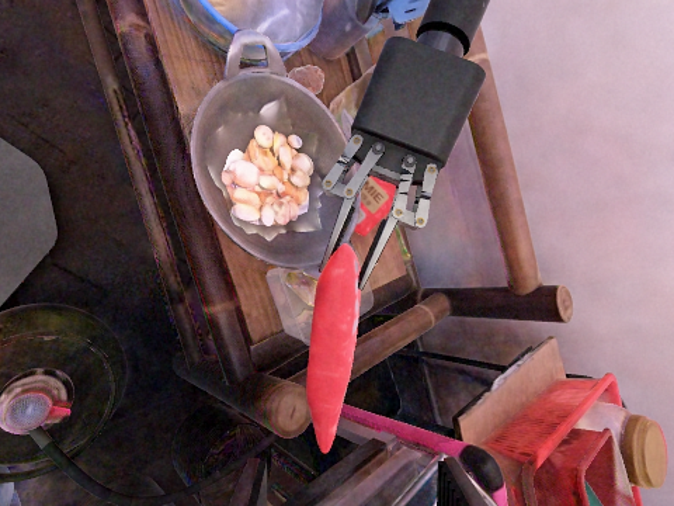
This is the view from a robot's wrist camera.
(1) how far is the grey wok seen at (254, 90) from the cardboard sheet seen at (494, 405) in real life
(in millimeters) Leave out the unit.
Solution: 587
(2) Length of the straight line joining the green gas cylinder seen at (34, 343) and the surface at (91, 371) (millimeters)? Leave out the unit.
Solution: 94
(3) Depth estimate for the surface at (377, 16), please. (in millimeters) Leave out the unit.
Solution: 623
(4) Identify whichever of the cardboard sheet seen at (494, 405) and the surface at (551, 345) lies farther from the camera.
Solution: surface at (551, 345)
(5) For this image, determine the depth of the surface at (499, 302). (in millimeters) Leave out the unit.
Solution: 665
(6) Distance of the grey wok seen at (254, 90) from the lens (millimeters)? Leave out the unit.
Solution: 544
